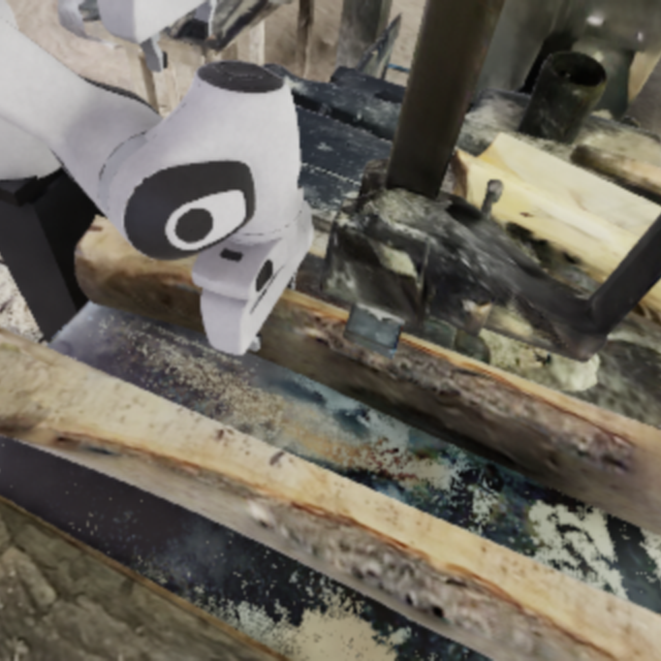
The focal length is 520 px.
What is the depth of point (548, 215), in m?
0.73
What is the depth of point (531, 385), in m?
0.58
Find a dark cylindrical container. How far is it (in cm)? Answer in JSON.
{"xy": [546, 110], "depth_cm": 98.4}
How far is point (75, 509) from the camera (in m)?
0.54
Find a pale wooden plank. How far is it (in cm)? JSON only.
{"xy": [614, 467], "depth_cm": 55.5}
